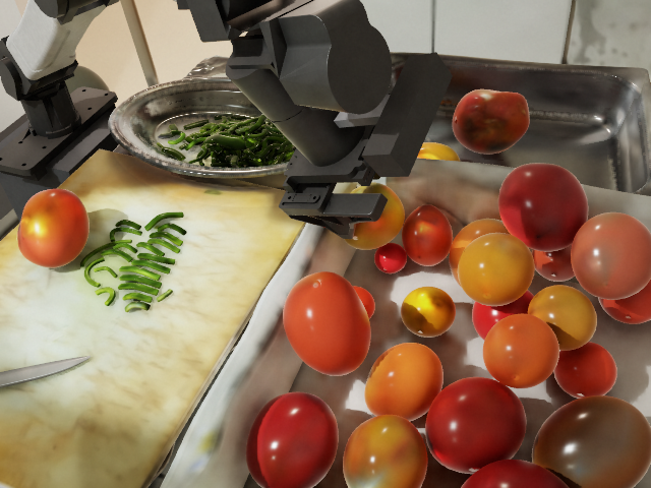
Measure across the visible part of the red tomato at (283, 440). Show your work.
Physical size ≈ 6.8 cm
Edges: (247, 440), (338, 440)
Apparent size = 338 - 247 = 91 px
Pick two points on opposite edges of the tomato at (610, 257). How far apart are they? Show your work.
Physical size ≈ 7.1 cm
Edges: (610, 212), (610, 299)
Apparent size = 299 - 212 = 87 px
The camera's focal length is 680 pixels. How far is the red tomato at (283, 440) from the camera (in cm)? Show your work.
Depth = focal length · physical size / apparent size = 680 · 6.8 / 91 = 50.8 cm
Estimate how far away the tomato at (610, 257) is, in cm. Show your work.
Depth = focal length · physical size / apparent size = 680 · 7.1 / 87 = 55.5 cm
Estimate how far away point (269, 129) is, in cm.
86.6
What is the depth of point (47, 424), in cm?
59.1
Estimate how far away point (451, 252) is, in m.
0.647
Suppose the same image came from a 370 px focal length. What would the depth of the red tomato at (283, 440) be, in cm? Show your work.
Depth = focal length · physical size / apparent size = 370 · 6.8 / 91 = 27.6 cm
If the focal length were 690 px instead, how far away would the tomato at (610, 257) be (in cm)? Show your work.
Depth = focal length · physical size / apparent size = 690 · 7.1 / 87 = 56.3 cm
